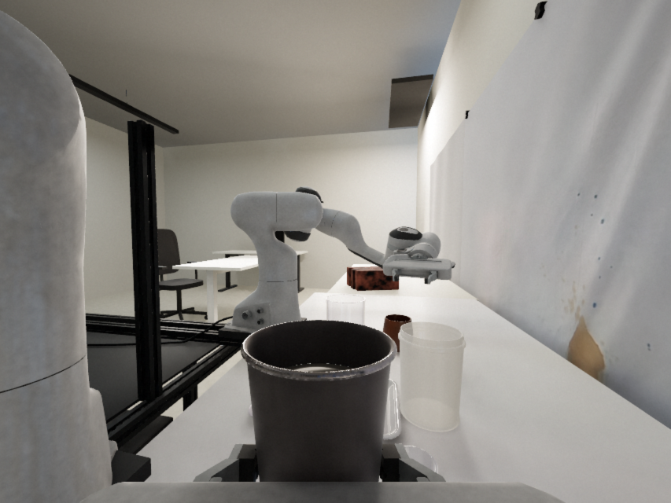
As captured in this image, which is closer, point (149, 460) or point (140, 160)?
point (149, 460)

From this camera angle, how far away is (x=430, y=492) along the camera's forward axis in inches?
4.90

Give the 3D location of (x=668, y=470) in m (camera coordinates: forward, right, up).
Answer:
(0.388, 0.411, -0.272)

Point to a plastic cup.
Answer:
(438, 343)

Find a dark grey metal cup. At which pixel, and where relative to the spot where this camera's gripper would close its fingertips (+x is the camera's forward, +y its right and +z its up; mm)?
[314,374], offset (-53, 1, 72)

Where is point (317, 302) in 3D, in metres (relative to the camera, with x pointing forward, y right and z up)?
(1.247, -0.087, -0.220)

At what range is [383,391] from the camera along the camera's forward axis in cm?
14.8

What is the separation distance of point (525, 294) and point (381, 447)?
107.1cm

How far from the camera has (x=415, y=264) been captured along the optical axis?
896mm

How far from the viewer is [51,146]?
0.16 m

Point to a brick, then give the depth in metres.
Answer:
(365, 277), 1.517 metres

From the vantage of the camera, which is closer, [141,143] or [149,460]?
[149,460]

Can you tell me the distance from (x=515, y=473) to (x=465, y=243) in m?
1.51

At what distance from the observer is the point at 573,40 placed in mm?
784

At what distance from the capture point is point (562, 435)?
1.461ft

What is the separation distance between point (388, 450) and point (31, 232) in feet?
0.90

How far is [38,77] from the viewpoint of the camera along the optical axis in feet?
0.49

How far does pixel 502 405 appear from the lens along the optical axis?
1.686ft

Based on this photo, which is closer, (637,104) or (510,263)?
(637,104)

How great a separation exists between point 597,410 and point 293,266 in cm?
65.9
